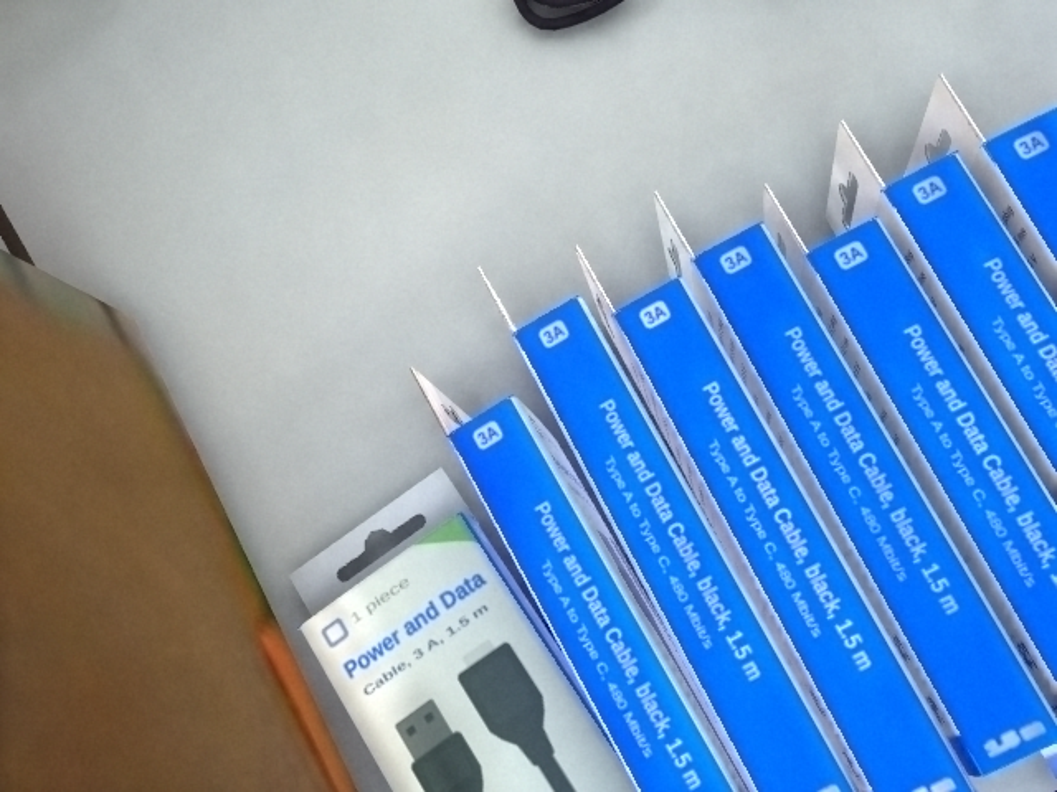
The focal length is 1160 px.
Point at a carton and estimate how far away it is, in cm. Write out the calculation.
Pixel: (608, 456)
Opposite edges: (626, 552), (701, 511)
Span in the image = sqrt((701 - 626)**2 + (552 - 511)**2) = 85 px
Physical span ~ 2.3 cm
Distance = focal length * physical span / span in the image = 1160 * 2.3 / 85 = 31.4 cm
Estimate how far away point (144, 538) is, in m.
0.336
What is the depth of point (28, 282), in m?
0.368
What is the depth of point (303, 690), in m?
0.376
